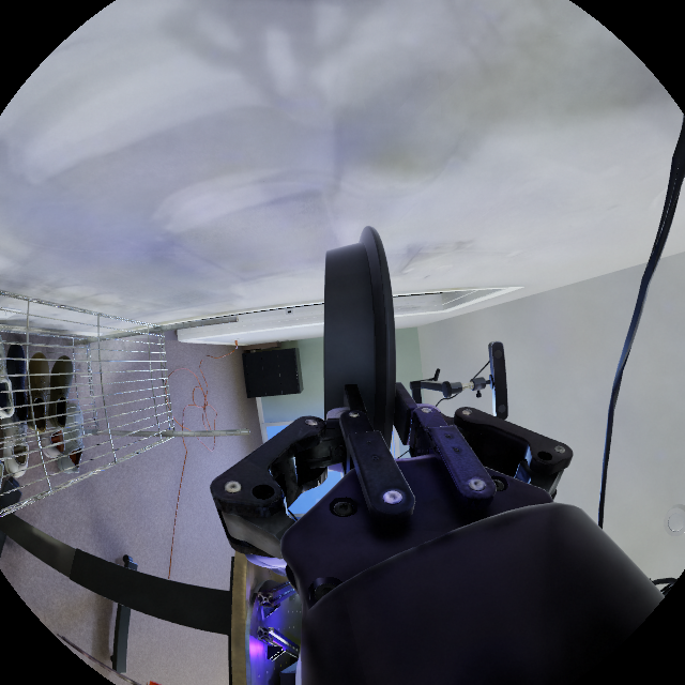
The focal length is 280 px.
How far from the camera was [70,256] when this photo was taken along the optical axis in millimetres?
306

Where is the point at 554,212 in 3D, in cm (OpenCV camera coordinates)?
(39.4, -24.1, 38.2)

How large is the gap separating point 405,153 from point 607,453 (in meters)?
0.325

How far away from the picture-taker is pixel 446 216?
16.98 inches

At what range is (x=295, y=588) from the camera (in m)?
0.055

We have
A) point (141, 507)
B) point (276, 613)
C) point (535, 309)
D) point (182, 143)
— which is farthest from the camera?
point (535, 309)

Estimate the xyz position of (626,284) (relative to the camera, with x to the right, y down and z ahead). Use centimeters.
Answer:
(124.3, -25.5, 77.2)

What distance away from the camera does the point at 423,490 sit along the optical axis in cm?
7.6

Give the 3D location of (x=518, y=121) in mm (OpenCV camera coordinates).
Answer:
(176, -221, 183)

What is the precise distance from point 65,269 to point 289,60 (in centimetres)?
53.5

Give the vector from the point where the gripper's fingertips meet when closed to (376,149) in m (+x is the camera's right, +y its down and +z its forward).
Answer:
(0.018, -0.239, 0.081)

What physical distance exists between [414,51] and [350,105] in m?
0.076

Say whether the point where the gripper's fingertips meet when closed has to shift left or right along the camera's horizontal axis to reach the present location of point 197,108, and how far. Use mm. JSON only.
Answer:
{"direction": "left", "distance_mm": 135}

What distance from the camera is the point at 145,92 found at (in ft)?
0.373

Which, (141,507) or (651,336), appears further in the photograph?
(141,507)

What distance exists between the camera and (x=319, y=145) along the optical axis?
0.773 feet

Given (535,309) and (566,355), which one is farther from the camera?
(535,309)

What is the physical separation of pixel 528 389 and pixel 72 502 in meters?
2.634

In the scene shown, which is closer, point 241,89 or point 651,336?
point 241,89

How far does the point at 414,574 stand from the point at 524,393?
2.097 m

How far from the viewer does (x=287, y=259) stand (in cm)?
58.6

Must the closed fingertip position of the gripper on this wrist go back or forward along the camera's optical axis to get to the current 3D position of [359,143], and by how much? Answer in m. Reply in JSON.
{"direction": "forward", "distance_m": 0.070}

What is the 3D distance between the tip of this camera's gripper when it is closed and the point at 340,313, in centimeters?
5.7

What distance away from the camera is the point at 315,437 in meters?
0.105

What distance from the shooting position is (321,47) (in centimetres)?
11.8

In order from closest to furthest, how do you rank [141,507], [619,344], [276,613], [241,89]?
1. [241,89]
2. [276,613]
3. [619,344]
4. [141,507]

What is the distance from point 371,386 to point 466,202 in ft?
1.215
